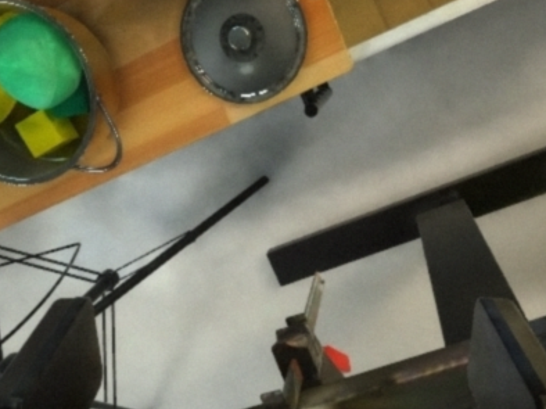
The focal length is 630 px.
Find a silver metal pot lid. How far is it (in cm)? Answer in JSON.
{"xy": [266, 47], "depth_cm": 47.5}
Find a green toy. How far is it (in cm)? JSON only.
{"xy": [31, 78], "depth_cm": 43.2}
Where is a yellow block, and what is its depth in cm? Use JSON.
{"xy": [43, 135], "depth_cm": 49.2}
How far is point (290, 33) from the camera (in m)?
0.472
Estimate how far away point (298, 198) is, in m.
1.111
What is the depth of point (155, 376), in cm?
126.9
